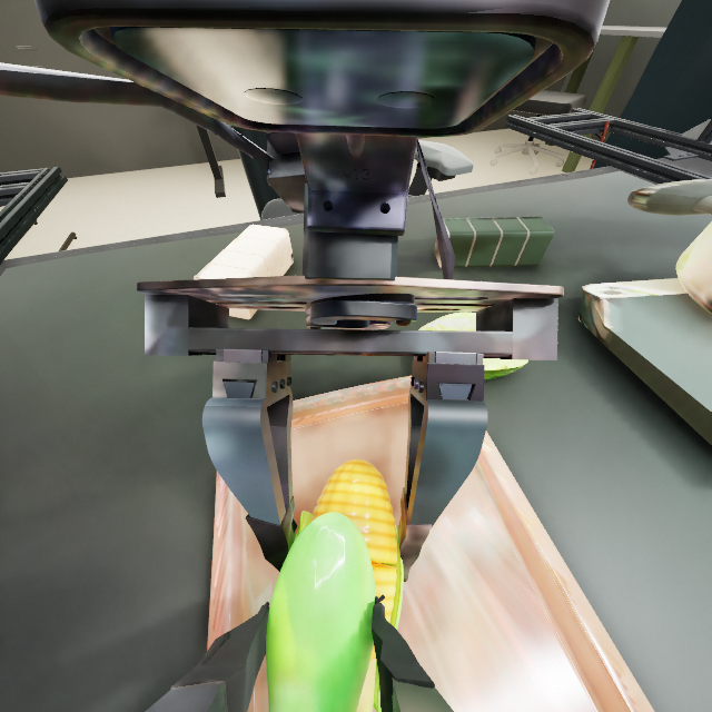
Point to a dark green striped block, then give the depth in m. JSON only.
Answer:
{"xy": [467, 246], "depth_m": 0.277}

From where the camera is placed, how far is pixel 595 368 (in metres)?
0.21

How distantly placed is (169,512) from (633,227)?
517 millimetres

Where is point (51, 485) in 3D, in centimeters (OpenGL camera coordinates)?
(-16.8, -7.1, -16.4)

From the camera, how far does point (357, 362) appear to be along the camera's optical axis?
0.720 feet

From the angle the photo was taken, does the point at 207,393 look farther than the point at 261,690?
Yes

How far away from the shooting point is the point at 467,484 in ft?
0.53

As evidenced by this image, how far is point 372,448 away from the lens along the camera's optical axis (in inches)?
6.84

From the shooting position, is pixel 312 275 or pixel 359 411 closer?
pixel 312 275

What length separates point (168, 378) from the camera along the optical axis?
21.2 cm

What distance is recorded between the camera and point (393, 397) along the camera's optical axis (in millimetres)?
191

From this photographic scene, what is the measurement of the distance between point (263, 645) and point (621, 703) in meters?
0.12

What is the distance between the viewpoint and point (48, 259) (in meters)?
0.32

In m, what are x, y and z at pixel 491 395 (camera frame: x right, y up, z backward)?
(0.090, -0.026, -0.199)

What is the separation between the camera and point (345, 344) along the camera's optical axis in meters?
0.11

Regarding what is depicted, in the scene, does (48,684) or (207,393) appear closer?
(48,684)

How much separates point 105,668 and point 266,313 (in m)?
0.21

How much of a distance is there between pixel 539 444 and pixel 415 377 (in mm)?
104
